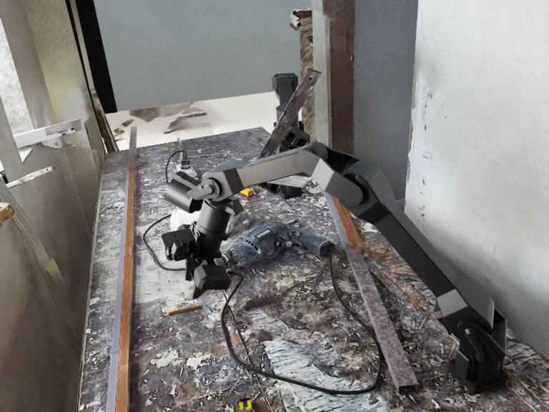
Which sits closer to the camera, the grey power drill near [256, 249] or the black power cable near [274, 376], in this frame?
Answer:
Should be the black power cable.
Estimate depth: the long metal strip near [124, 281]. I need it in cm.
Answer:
I'd estimate 98.9 centimetres.
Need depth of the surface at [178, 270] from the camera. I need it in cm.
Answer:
Its depth is about 103.8 centimetres.
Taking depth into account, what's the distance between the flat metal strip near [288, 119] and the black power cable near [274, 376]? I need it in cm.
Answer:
It comes to 49.1 centimetres.
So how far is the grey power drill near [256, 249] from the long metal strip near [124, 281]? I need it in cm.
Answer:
It's about 31.2 centimetres.
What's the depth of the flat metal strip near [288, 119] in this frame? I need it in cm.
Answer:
Roughly 88.5 centimetres.
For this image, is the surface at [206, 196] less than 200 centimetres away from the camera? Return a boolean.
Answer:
True
